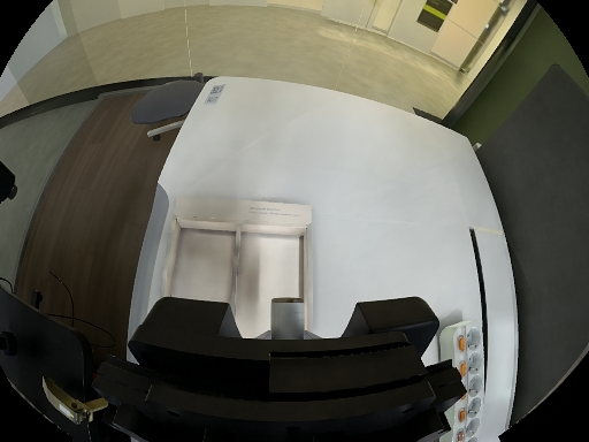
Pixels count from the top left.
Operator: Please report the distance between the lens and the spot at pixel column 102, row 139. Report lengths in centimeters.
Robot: It's roughly 113.5 centimeters from the lens.
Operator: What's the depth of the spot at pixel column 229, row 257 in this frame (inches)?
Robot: The spot at pixel column 229, row 257 sits about 11.0 inches away.
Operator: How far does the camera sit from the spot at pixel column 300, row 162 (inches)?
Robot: Close to 14.3 inches.
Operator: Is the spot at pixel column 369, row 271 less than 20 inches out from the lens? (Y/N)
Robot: Y
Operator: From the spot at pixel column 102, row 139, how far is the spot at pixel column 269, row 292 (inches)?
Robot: Just about 68.3 inches.
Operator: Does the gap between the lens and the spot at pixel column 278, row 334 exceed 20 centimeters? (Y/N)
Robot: N
